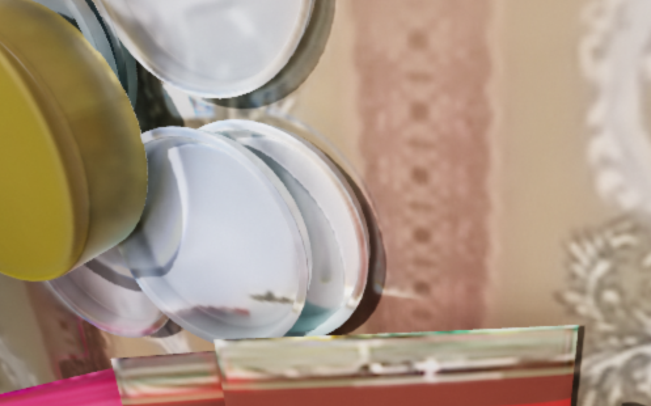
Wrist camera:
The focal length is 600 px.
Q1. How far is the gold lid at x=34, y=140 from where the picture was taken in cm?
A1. The depth is 11.4 cm.

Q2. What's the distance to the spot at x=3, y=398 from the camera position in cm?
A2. The depth is 13.2 cm.

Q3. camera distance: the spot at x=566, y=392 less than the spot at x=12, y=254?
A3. yes

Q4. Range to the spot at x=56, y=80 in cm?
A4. It's 11.0 cm away.

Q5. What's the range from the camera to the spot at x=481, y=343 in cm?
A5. Its depth is about 10.4 cm.

